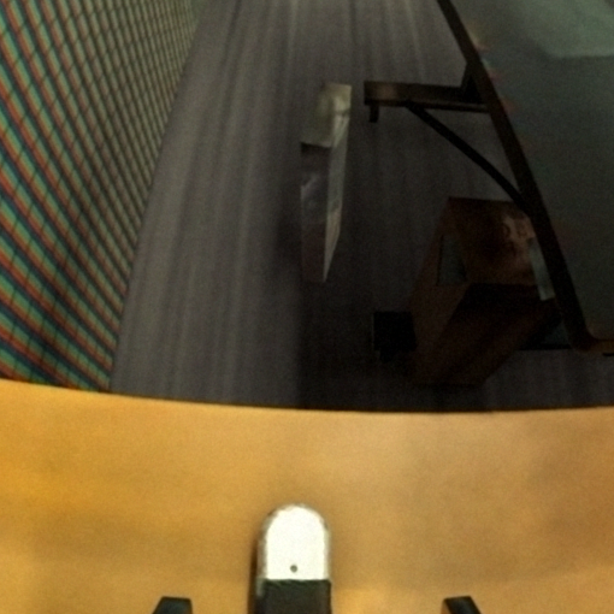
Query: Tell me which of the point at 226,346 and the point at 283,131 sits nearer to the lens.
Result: The nearer one is the point at 226,346.
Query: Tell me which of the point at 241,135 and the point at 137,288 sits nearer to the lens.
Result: The nearer one is the point at 137,288.
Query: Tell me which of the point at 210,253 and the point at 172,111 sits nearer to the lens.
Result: The nearer one is the point at 210,253.
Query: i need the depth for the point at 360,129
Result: About 124 cm.
